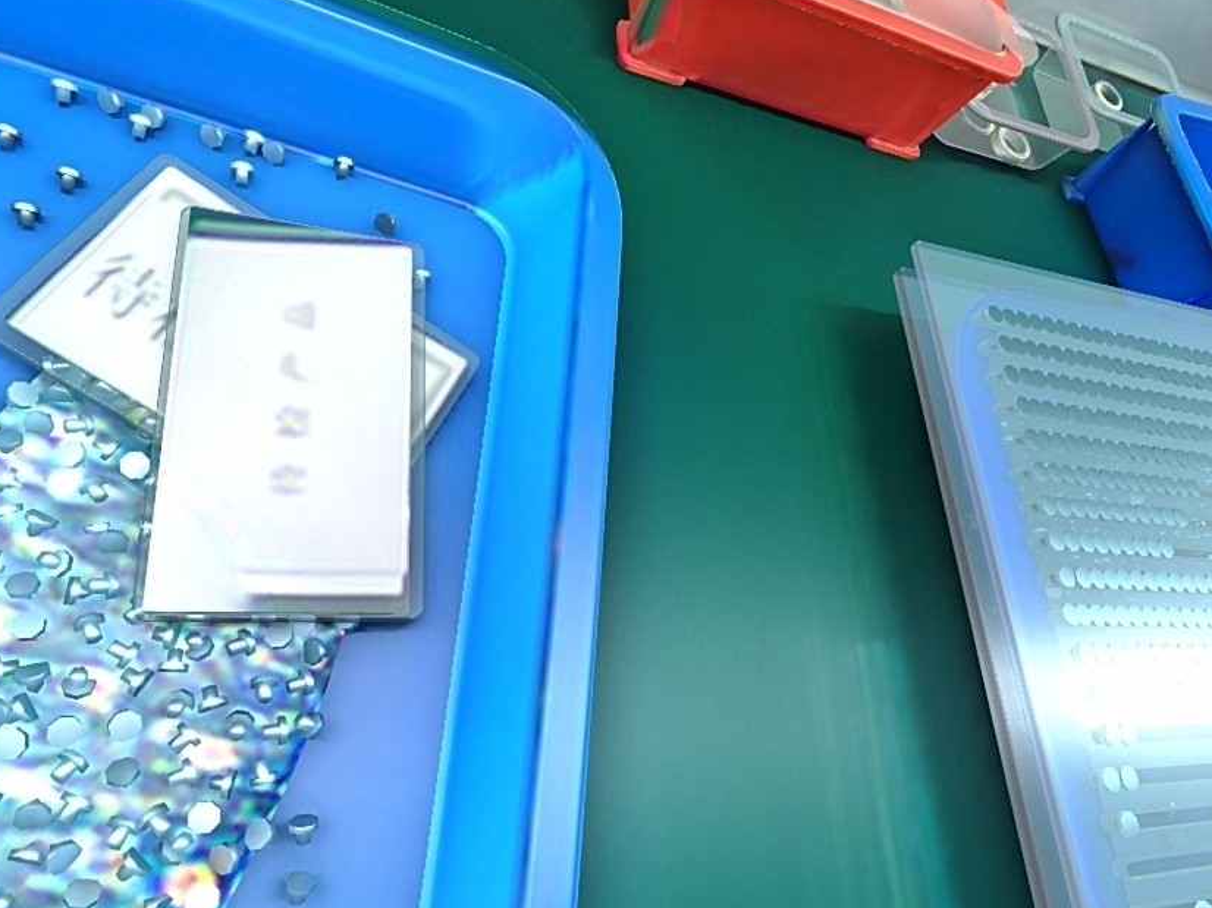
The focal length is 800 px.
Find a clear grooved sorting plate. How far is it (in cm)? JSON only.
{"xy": [1043, 876], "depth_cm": 19.0}
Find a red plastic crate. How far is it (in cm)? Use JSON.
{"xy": [888, 55], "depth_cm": 28.7}
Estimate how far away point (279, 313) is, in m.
0.192
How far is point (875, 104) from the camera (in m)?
0.307
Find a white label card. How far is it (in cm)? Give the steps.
Location: (305, 407)
Endpoints: (155, 413), (425, 417)
Apparent size = √((425 - 155)² + (417 - 413)²) = 270 px
Real size ≈ 5.9 cm
Distance from the camera = focal length × real size / apparent size = 800 × 5.9 / 270 = 17.5 cm
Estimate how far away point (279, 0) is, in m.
0.201
